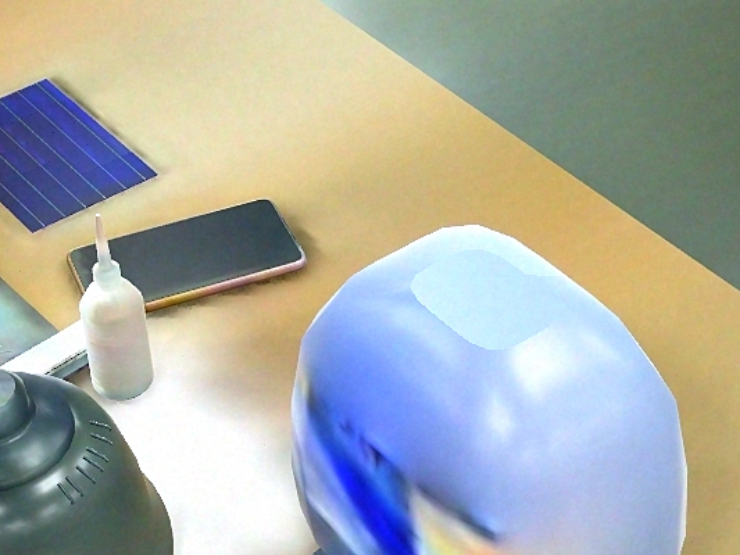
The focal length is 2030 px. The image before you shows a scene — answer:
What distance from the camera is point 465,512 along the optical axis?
43.23 inches

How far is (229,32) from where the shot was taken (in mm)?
1731

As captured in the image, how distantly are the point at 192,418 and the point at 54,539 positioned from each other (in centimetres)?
22.4

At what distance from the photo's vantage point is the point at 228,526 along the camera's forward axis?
129.7 cm

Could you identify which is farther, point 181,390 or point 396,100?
point 396,100

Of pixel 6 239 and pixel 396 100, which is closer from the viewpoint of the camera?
pixel 6 239

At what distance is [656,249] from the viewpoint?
149.2 centimetres

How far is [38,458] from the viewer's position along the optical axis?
3.819 ft

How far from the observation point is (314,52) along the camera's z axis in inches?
67.08

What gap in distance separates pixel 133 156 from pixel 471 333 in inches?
22.15

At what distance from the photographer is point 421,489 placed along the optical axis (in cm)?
111.6

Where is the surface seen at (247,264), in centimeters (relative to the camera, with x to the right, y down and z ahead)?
(-8.9, -1.0, 148.0)

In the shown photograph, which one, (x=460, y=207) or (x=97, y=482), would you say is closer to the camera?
(x=97, y=482)

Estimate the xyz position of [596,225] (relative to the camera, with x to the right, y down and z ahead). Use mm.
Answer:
(169, -39, 1515)

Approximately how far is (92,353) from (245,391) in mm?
108

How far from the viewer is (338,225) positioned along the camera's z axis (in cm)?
152.6

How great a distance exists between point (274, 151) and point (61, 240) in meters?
0.19
